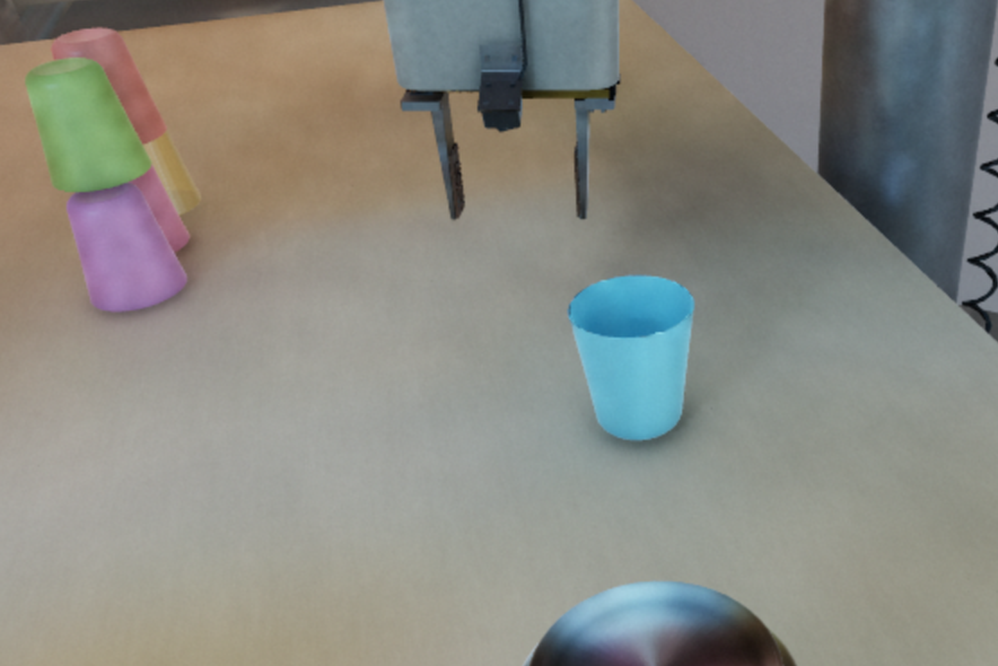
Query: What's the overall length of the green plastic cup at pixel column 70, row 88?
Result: The true length of the green plastic cup at pixel column 70, row 88, not its pixel size, is 3.9 inches.
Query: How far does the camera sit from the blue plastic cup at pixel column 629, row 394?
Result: From where the picture was taken, the blue plastic cup at pixel column 629, row 394 is about 24.6 inches away.
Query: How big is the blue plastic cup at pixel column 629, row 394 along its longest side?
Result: The longest side of the blue plastic cup at pixel column 629, row 394 is approximately 4.0 inches.
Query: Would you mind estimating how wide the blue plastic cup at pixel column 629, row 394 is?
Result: The estimated width of the blue plastic cup at pixel column 629, row 394 is 2.6 inches.
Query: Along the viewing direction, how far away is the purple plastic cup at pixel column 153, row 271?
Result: From where the picture was taken, the purple plastic cup at pixel column 153, row 271 is about 32.7 inches away.
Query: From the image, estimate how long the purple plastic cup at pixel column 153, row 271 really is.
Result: Taking its longest dimension, the purple plastic cup at pixel column 153, row 271 measures about 3.7 inches.
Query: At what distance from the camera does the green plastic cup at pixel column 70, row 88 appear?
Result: In camera coordinates, the green plastic cup at pixel column 70, row 88 has a depth of 30.6 inches.
